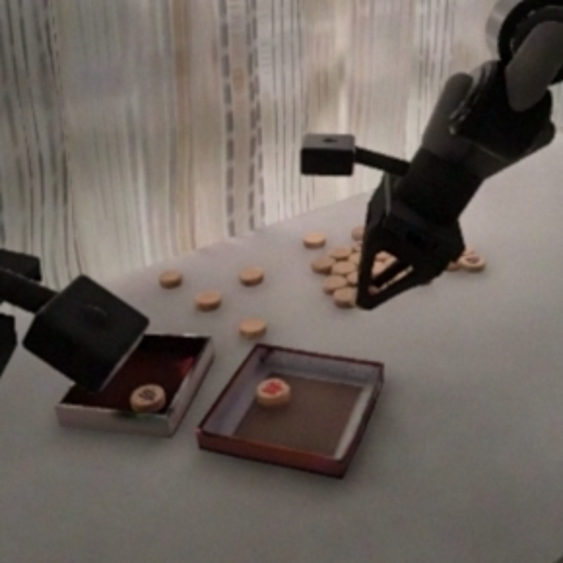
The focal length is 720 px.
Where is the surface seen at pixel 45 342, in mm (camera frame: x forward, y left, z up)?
(321, 103, -26)

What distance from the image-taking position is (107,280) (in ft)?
2.649

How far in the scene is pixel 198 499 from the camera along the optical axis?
51.7 centimetres

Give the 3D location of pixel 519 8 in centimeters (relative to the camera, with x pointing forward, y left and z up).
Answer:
(46.1, -15.8, 18.1)

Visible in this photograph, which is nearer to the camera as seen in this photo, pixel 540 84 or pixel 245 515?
pixel 540 84

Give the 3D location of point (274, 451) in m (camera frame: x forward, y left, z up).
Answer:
(0.529, 0.004, -0.120)

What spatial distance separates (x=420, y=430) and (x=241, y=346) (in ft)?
0.627

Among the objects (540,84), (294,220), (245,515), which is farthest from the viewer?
(294,220)

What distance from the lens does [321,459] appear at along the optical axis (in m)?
0.516

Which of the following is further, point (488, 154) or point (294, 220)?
point (294, 220)

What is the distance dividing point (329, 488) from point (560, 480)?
159 mm

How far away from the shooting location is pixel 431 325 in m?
0.682

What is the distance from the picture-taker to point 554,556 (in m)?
0.454

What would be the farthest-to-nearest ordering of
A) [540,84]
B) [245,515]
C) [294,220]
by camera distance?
1. [294,220]
2. [245,515]
3. [540,84]

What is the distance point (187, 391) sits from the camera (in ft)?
1.975

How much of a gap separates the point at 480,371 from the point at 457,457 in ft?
0.347

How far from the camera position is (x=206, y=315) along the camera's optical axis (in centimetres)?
72.8

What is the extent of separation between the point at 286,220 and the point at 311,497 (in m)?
0.461

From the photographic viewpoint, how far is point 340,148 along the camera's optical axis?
1.758ft

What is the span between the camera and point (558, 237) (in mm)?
816

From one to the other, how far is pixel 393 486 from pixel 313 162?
0.784 feet

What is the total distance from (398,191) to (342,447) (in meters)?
0.198
